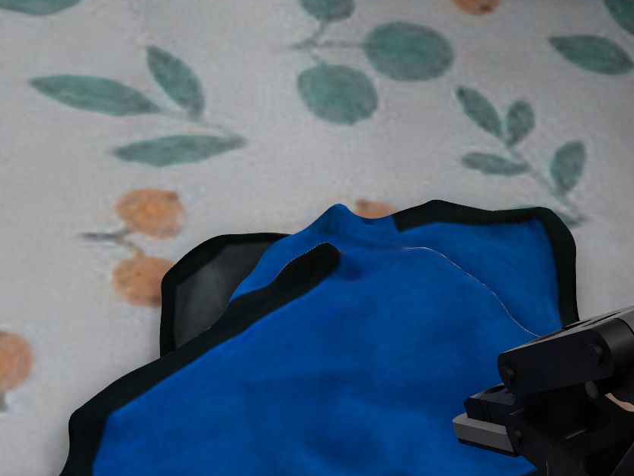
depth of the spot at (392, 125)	560 millimetres
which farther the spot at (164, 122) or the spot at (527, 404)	The spot at (164, 122)
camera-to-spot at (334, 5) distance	591 millimetres
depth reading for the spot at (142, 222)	521 millimetres
